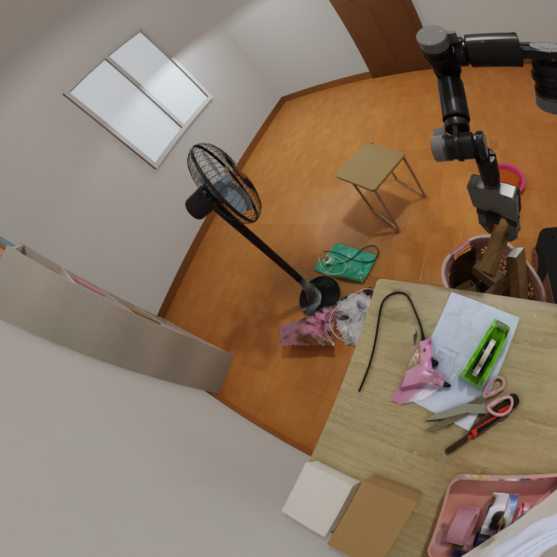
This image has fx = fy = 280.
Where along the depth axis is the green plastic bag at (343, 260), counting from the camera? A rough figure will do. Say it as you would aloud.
one hundred eighty-eight centimetres
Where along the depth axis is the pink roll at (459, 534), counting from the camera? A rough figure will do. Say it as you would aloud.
thirty-three centimetres
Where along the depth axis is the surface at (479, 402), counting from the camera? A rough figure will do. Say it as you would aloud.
fifty-two centimetres
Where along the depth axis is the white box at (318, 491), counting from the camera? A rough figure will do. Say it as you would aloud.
fifty-eight centimetres
